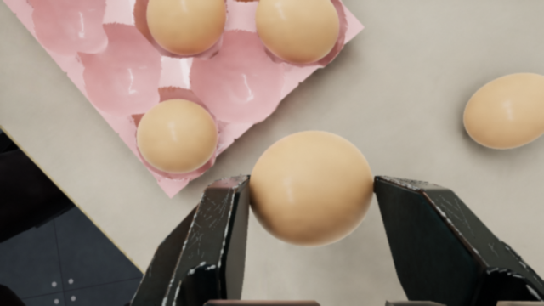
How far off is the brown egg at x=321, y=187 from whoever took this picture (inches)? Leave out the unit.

3.5

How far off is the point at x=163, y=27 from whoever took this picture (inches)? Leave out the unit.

6.4

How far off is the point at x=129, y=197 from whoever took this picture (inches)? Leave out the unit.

8.0

